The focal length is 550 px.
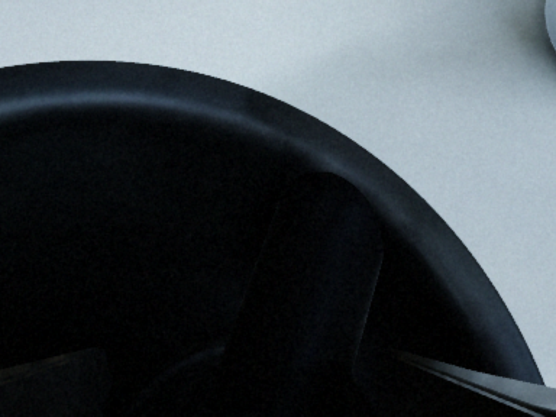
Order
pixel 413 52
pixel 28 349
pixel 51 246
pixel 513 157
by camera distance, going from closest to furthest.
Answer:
pixel 51 246 < pixel 28 349 < pixel 513 157 < pixel 413 52

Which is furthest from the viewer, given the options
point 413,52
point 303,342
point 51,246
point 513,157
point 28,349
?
point 413,52

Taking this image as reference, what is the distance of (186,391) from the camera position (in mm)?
237

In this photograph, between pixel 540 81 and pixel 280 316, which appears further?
pixel 540 81

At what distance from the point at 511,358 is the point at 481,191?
0.564 feet

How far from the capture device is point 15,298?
0.495ft

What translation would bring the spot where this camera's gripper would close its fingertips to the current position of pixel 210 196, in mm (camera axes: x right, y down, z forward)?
(-9, -37, 20)

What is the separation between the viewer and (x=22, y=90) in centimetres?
11.5

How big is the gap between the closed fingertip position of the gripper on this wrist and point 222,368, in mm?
11

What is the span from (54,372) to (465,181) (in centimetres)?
22.6

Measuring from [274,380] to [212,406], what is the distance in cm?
1.4

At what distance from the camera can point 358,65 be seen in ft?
1.017

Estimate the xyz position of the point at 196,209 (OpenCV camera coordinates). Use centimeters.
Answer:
(-2.2, 0.0, 14.5)

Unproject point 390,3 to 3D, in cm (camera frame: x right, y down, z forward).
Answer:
(6.7, -12.2, 32.8)

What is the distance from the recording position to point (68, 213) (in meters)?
0.139

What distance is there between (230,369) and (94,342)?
108 millimetres

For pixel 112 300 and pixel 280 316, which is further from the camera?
pixel 112 300

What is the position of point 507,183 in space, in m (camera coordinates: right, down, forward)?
(0.110, -0.012, 0.267)

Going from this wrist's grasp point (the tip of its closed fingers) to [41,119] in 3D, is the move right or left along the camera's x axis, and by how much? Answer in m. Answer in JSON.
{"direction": "left", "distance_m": 0.043}

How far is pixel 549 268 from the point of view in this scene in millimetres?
246

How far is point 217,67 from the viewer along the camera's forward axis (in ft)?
1.057

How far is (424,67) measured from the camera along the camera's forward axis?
30.4 cm

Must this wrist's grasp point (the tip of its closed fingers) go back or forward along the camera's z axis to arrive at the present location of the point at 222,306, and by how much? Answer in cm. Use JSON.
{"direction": "forward", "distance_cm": 9.3}

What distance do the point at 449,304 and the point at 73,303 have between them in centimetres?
11.6

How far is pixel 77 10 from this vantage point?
0.360 metres

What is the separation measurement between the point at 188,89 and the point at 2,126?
0.134 ft

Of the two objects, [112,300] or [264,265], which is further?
[112,300]
